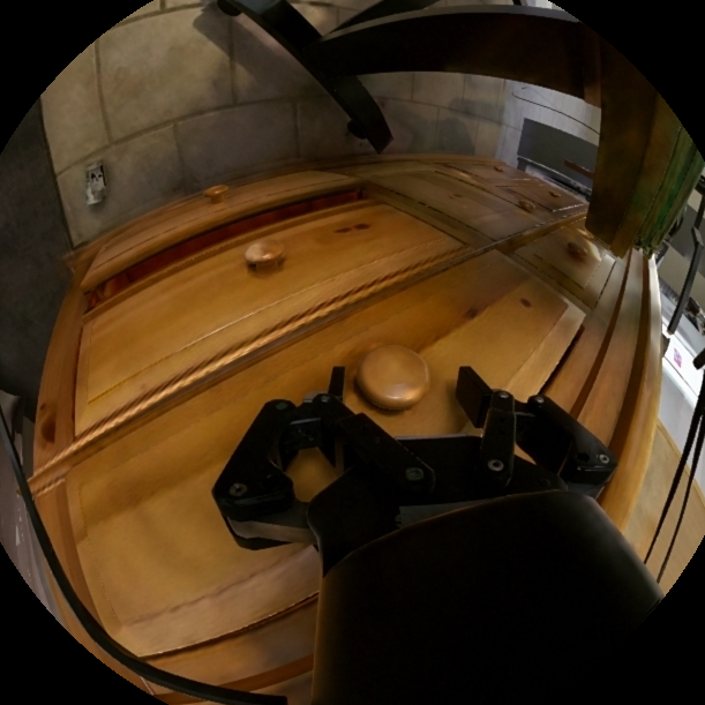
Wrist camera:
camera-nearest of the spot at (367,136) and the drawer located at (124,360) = The drawer located at (124,360).
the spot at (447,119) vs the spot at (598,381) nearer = The spot at (598,381).
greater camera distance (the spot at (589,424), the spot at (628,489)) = The spot at (589,424).
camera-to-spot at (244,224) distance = 55.4 cm.
